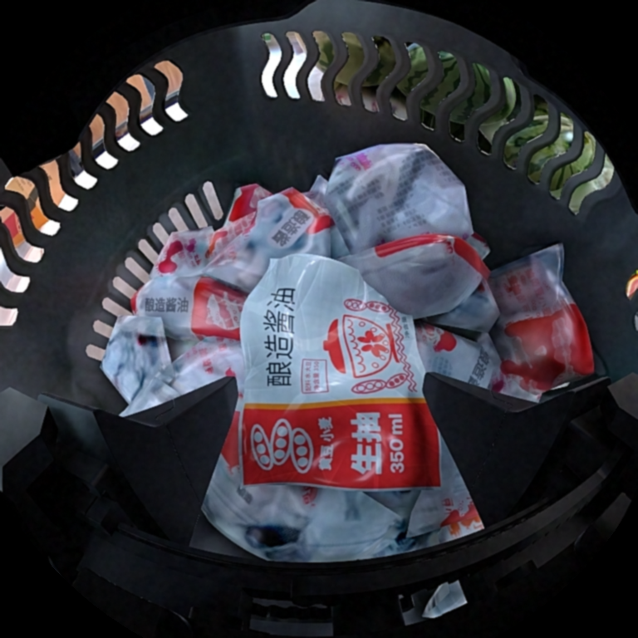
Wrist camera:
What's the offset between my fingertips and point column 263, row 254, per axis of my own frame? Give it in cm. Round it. Left by 5 cm; up by 6 cm; forward by 9 cm.
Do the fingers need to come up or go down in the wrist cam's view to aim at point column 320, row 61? Up.
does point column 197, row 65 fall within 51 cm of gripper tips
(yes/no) Yes.
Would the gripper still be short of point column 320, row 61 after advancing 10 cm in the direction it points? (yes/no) Yes.
